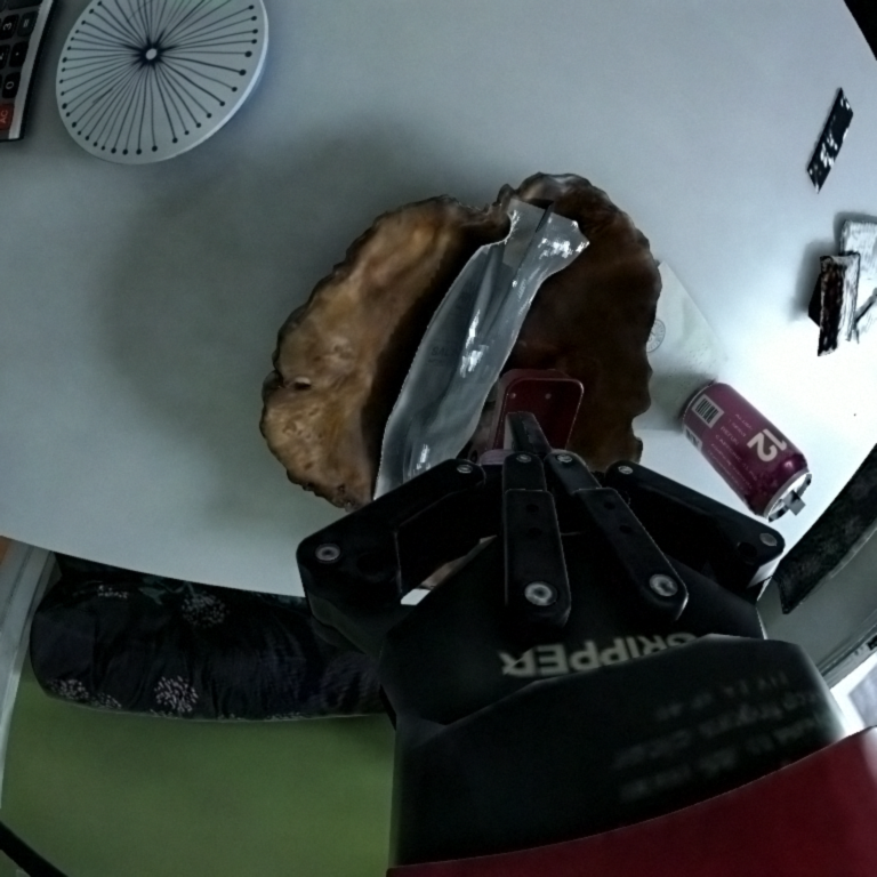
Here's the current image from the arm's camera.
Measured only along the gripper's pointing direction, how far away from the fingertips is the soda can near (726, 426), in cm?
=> 11.8 cm
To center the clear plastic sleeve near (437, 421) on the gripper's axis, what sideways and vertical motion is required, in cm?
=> 3.3 cm left, then 2.6 cm down
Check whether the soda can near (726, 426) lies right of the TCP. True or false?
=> true
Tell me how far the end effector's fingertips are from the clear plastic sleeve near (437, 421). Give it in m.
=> 0.080 m
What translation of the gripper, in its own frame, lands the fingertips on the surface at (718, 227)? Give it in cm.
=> 17.0 cm right, then 10.4 cm up, then 13.1 cm forward
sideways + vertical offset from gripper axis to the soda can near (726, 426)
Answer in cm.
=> 20.2 cm right, then 4.9 cm down
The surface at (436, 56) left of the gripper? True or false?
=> true
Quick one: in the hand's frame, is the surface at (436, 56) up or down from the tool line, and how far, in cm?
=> 17.5 cm up
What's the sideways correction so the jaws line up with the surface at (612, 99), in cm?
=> 6.7 cm right
